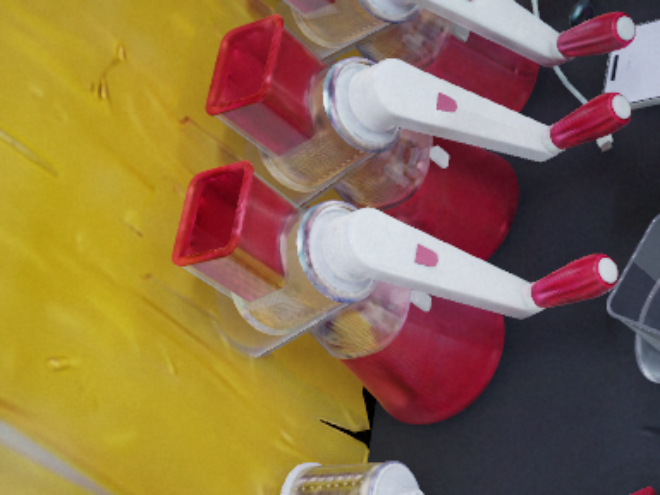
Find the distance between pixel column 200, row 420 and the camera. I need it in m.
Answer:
Approximately 1.173 m.
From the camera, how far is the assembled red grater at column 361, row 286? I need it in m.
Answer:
Approximately 1.138 m.
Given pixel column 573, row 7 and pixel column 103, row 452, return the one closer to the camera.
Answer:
Pixel column 103, row 452.
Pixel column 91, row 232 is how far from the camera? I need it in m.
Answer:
Approximately 1.129 m.
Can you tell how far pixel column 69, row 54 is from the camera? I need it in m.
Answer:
Approximately 1.144 m.
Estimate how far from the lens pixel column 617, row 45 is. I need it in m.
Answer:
Approximately 1.194 m.
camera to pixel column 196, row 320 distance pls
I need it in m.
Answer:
Approximately 1.189 m.
